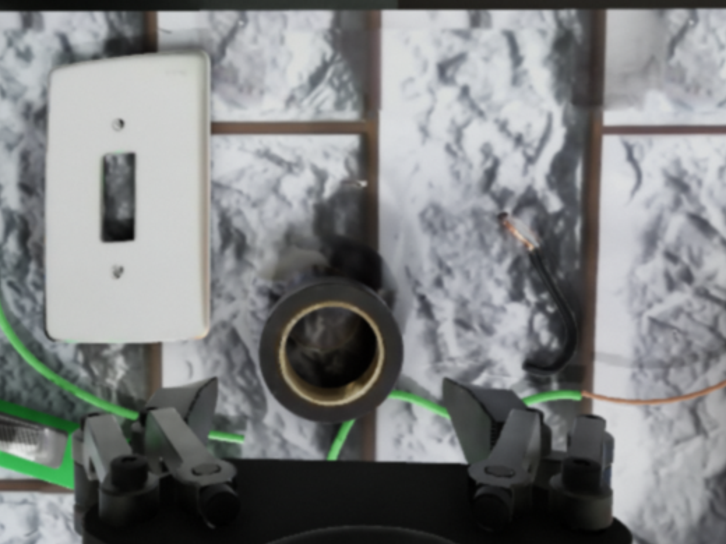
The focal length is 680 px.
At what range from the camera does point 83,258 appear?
27.3 centimetres

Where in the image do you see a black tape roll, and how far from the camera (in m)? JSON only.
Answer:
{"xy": [312, 396], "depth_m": 0.279}

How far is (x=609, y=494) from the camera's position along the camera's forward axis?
0.12 metres

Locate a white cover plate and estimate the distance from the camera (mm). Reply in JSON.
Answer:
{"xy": [87, 119], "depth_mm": 265}

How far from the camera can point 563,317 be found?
296 millimetres

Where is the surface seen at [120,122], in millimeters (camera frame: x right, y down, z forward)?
(-100, -62, 268)

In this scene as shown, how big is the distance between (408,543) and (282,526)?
1.31 inches

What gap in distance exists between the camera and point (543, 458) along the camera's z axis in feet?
0.55

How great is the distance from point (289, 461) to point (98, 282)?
6.57 inches

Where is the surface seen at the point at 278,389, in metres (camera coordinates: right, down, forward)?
(-0.035, 0.046, 0.274)

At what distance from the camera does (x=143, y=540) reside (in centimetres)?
10.8

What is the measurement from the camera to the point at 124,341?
0.28 metres

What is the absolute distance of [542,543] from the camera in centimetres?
11.6

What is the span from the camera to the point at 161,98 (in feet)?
0.87
